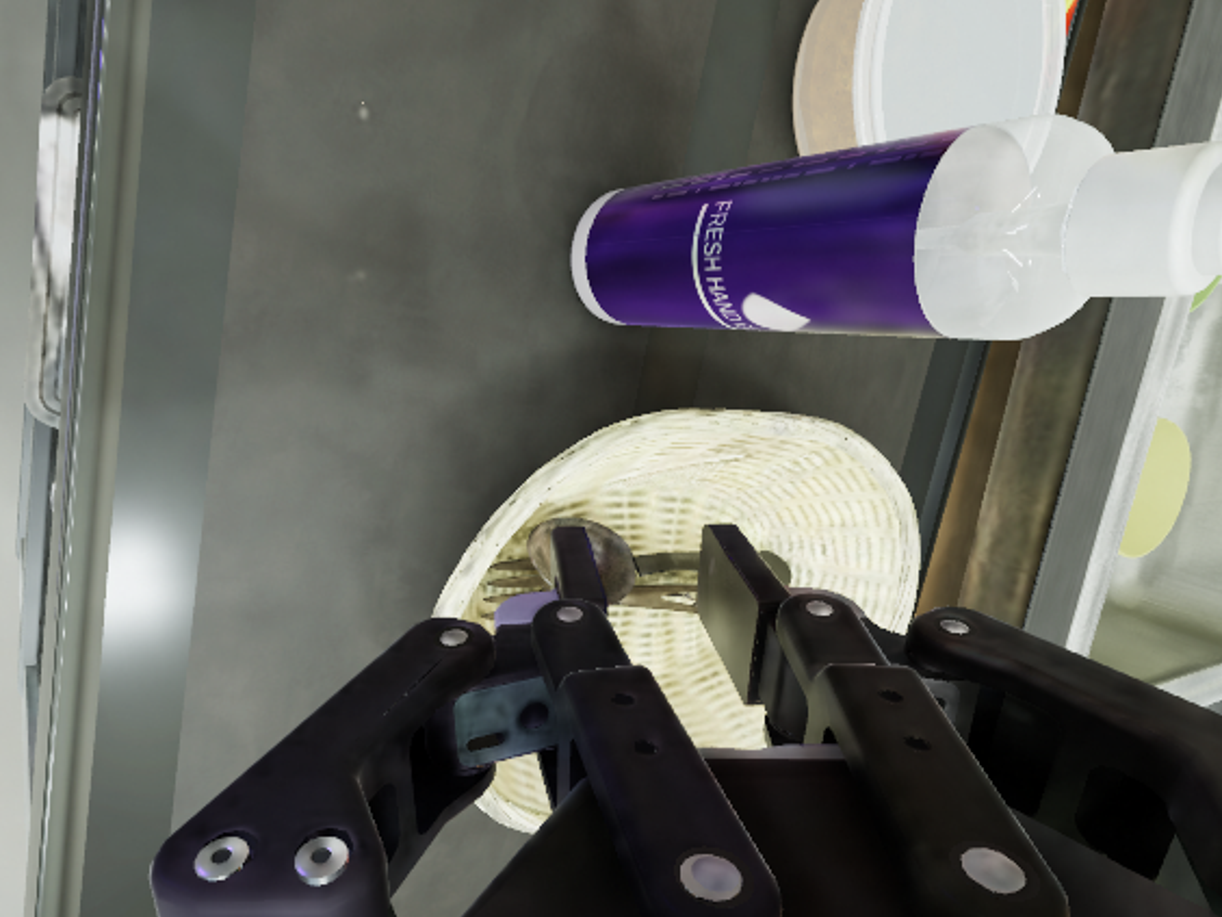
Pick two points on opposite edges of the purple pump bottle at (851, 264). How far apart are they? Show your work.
True size ≈ 4.6 cm
Opposite edges: (832, 151), (863, 333)
Apparent size = √((863 - 832)² + (333 - 151)²) = 185 px
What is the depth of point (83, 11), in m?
0.46
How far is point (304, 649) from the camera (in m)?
0.27
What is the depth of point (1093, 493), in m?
0.46
